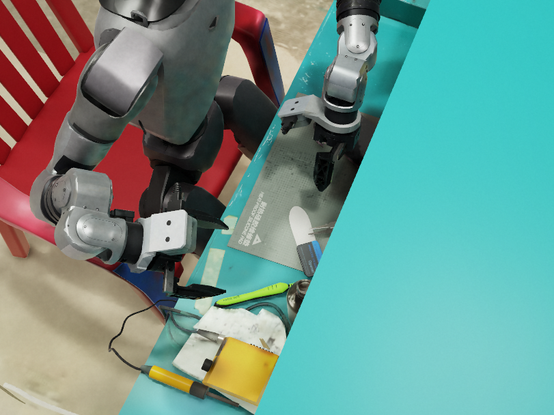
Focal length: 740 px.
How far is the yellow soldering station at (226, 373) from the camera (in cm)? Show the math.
Physical size ≈ 8.0 cm
Edge pixels: (219, 391), (239, 340)
Apparent size = √((239 − 219)² + (391 − 340)²) = 55 px
Depth = focal length × physical size / apparent size = 740 × 8.0 / 55 = 107.6 cm
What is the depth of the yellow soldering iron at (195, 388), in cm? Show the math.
Physical size ≈ 16.1 cm
Edge pixels: (140, 366), (238, 406)
Apparent size = √((238 − 140)² + (406 − 366)²) = 106 px
Depth = focal length × physical size / apparent size = 740 × 16.1 / 106 = 112.4 cm
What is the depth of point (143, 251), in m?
0.871
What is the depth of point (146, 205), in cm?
127.7
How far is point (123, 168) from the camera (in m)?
1.595
